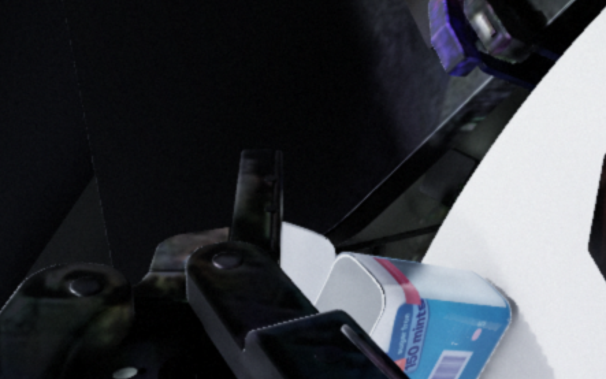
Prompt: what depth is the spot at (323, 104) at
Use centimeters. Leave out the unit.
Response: 69.8

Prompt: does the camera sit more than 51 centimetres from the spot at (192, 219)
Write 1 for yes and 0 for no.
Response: 1

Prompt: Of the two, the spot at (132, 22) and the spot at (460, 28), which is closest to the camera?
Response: spot at (460, 28)

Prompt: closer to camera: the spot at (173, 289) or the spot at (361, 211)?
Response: spot at (173, 289)

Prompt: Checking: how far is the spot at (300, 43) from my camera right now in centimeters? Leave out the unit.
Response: 73.5

